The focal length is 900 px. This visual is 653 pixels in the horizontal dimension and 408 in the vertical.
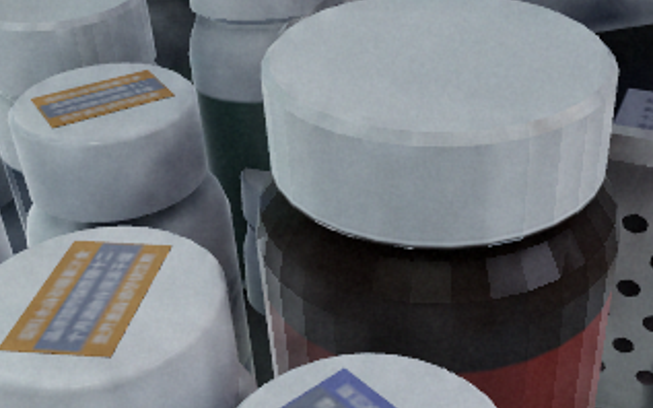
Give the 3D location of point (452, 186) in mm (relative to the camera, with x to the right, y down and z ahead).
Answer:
(18, -2, 126)

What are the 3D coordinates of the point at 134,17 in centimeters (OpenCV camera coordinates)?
(-4.8, -4.7, 23.8)

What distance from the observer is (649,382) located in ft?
0.735

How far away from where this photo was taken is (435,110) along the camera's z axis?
0.129 m

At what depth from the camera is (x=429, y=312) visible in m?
0.135

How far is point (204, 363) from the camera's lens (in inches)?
5.18

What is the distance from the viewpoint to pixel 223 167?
266mm

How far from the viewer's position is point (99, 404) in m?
0.123

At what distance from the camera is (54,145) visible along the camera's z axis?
0.186m

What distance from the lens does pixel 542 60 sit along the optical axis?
14.2 cm

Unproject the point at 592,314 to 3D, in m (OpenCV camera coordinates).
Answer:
(0.045, 0.019, 0.148)

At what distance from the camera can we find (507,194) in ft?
0.421
